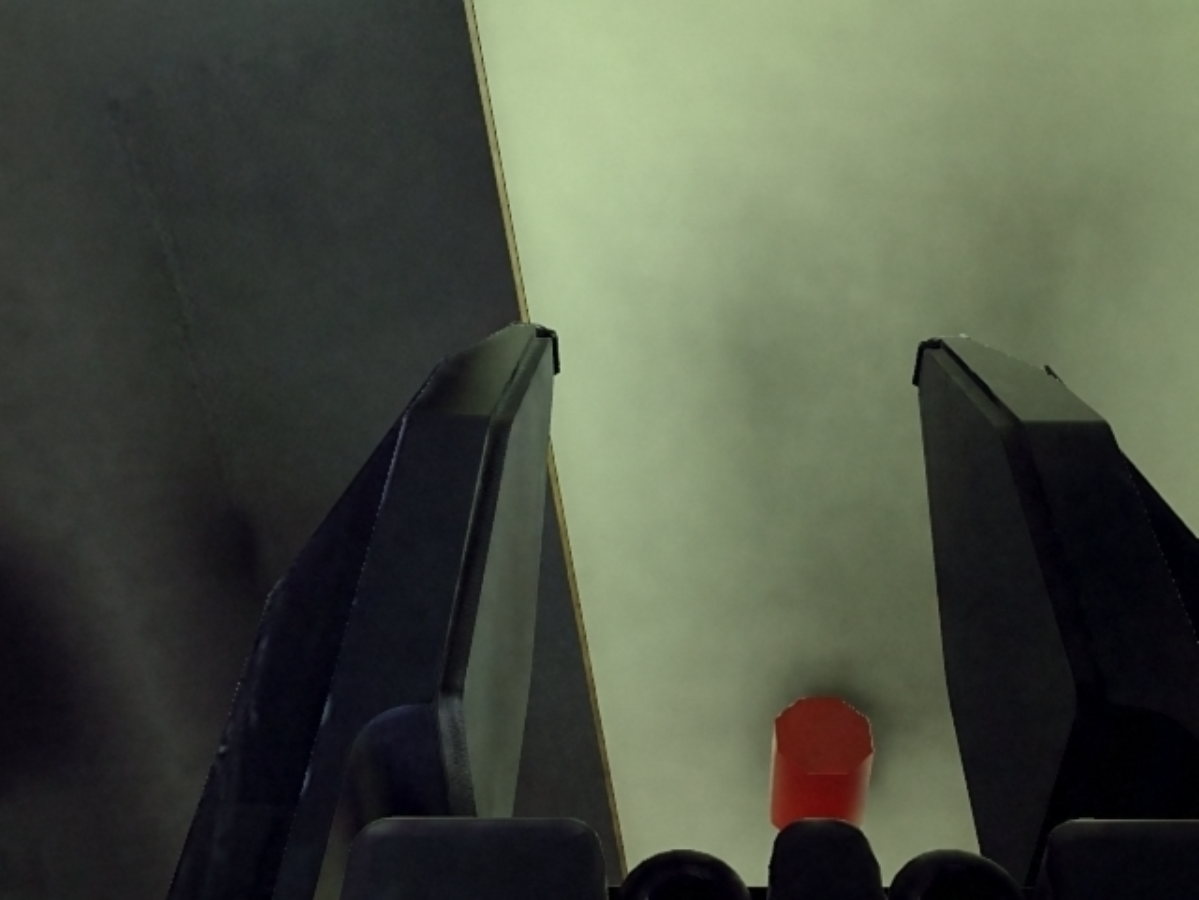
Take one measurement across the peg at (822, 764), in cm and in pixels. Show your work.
Real size ≈ 1.6 cm
Edges: (770, 764), (871, 764)
Size in the image = 871 − 770 = 101 px
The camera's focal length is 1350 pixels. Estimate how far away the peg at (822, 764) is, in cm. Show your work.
Depth = focal length × real size ÷ size in the image = 1350 × 1.6 ÷ 101 = 21.4 cm
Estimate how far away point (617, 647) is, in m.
0.22
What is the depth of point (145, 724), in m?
1.23
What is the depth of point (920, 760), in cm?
23.0
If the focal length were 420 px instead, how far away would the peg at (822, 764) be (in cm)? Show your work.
Depth = focal length × real size ÷ size in the image = 420 × 1.6 ÷ 101 = 6.7 cm
